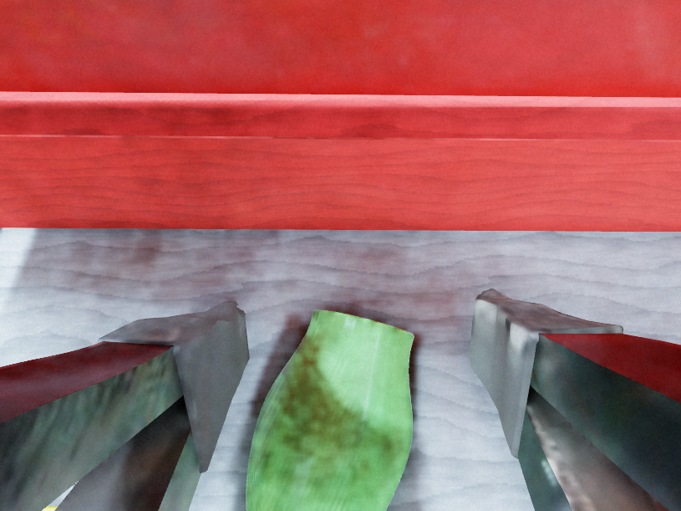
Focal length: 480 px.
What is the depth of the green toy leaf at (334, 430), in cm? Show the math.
Real span: about 3.3 cm
Opposite edges: (259, 417), (410, 445)
Apparent span = sqrt((410 - 259)^2 + (445 - 417)^2) = 154 px
Depth = focal length * real span / apparent span = 480 * 3.3 / 154 = 10.3 cm
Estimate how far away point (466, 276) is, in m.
0.125
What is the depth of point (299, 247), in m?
0.129
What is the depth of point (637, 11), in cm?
7.8
